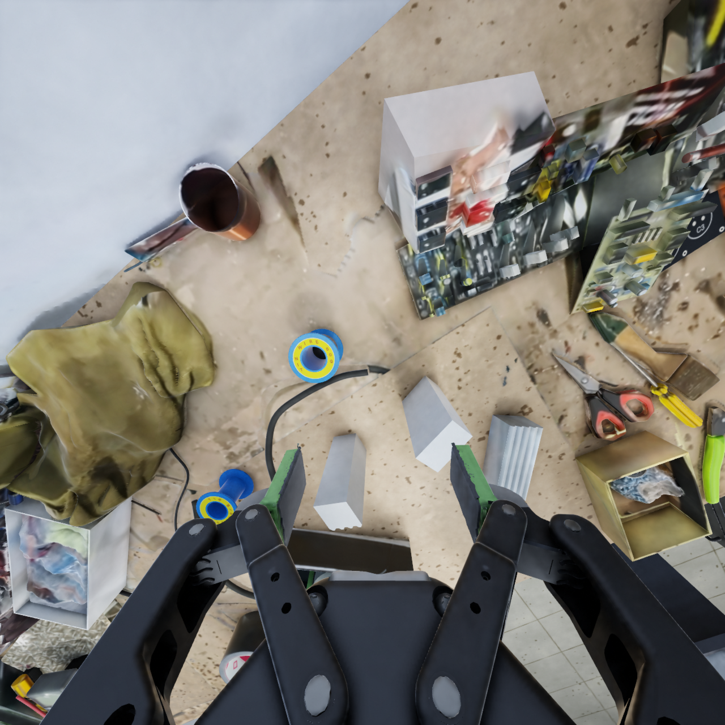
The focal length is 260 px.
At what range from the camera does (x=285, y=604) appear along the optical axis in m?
0.068

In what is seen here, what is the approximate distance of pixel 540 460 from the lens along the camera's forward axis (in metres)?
0.319

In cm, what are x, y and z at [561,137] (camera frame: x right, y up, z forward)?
(13.3, 15.0, 17.3)

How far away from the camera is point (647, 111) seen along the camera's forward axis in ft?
0.536

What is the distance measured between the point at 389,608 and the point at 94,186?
307 millimetres

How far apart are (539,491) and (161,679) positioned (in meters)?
0.389

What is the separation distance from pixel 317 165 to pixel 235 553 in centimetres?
30.3

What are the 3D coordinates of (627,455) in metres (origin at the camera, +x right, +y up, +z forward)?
(0.292, -0.102, 0.287)

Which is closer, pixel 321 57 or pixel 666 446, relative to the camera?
pixel 321 57

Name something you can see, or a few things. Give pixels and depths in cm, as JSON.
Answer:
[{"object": "pale circuit board", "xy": [623, 256], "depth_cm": 21.7}, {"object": "blue solder spool", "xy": [298, 359], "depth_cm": 25.4}, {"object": "olive cloth", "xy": [111, 387], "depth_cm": 27.7}, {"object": "open gold box", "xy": [687, 514], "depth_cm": 30.2}]

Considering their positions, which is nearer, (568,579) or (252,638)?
(568,579)

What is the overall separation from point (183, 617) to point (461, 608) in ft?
0.301

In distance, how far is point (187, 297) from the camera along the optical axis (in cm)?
29.0

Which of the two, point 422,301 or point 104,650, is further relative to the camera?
point 422,301

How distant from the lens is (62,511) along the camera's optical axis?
0.979ft

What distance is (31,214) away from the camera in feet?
0.593

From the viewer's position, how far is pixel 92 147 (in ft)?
0.553

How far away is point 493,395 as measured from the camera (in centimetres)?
30.1
